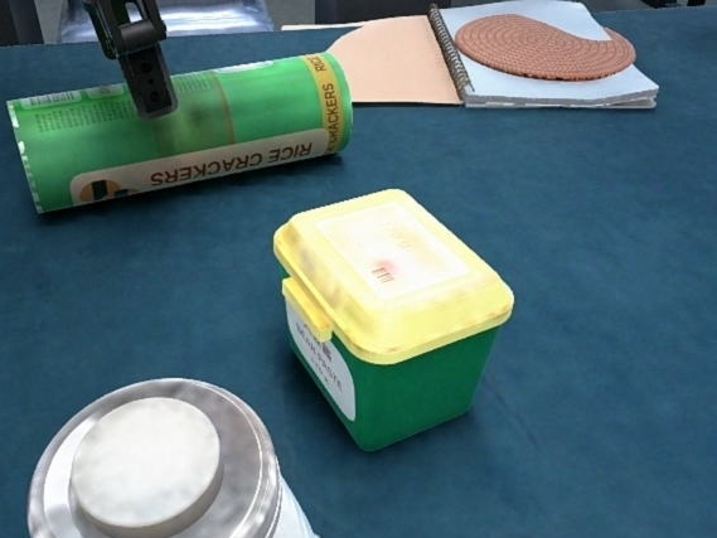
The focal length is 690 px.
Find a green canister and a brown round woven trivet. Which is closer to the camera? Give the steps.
Green canister: pixel (141, 155), depth ≈ 39.5 cm
Brown round woven trivet: pixel (585, 62), depth ≈ 57.2 cm
Depths: 39.5 < 57.2
Closer to the camera: green canister
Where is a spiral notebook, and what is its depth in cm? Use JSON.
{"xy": [369, 72], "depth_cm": 57.6}
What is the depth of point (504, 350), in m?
0.330
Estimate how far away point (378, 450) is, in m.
0.285
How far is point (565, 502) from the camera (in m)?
0.267
